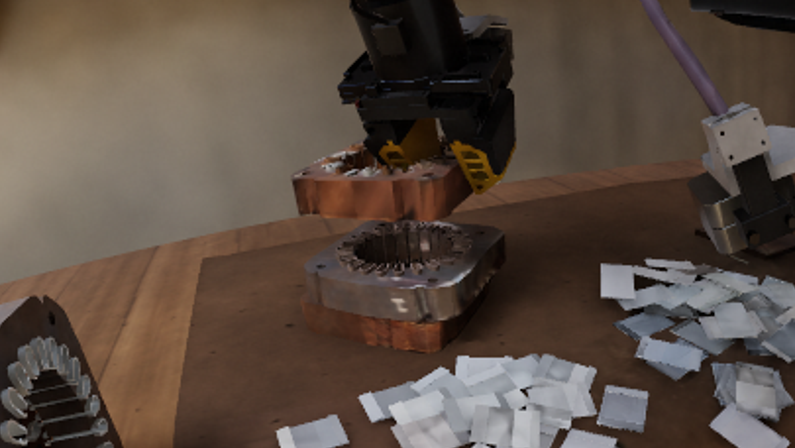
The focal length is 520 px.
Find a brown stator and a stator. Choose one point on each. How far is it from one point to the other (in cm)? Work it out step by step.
Brown stator: pixel (320, 181), depth ≈ 32.6 cm
Stator: pixel (442, 291), depth ≈ 31.3 cm
Difference across the image ≈ 10.2 cm
Depth difference = 32.6 - 31.3 = 1.3 cm
Straight-line distance = √(difference across the image² + depth difference²) = √(10.2² + 1.3²) = 10.3 cm
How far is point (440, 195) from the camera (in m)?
0.296
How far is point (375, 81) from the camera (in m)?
0.280
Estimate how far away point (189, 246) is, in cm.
63.3
